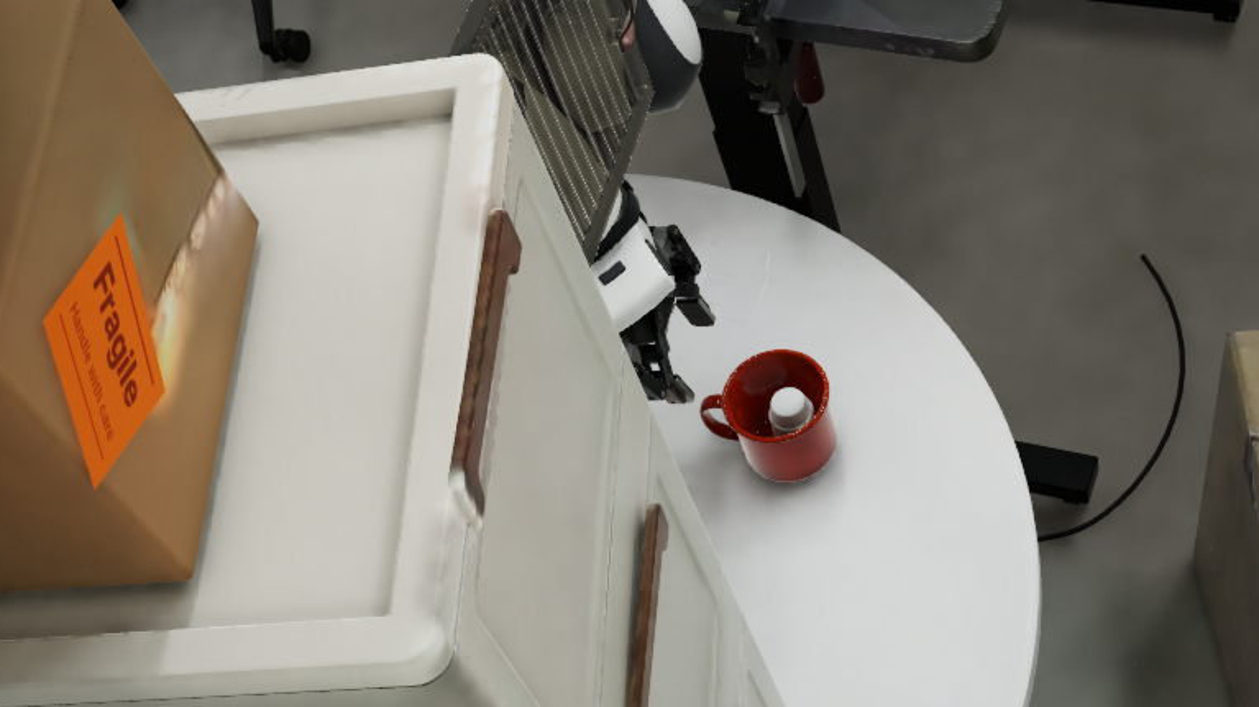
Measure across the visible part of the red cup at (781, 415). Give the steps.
Real size ≈ 11.3 cm
Edges: (735, 369), (828, 462)
Size in pixels = √((828 − 735)² + (462 − 369)²) = 132 px
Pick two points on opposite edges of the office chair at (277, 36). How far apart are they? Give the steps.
Real size ≈ 11.2 cm
Edges: (253, 13), (304, 62)
Size in pixels = √((304 − 253)² + (62 − 13)²) = 71 px
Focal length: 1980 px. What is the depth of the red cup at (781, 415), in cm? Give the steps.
Distance from the camera = focal length × real size ÷ size in pixels = 1980 × 11.3 ÷ 132 = 169.5 cm
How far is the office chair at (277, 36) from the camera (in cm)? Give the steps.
Distance from the camera = focal length × real size ÷ size in pixels = 1980 × 11.2 ÷ 71 = 312.3 cm
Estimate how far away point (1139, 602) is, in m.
2.35
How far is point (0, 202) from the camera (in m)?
0.69
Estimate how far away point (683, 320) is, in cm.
180.2
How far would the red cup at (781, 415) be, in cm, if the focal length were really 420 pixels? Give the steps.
Distance from the camera = focal length × real size ÷ size in pixels = 420 × 11.3 ÷ 132 = 36.0 cm
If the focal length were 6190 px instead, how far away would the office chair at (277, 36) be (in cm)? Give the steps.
Distance from the camera = focal length × real size ÷ size in pixels = 6190 × 11.2 ÷ 71 = 976.5 cm
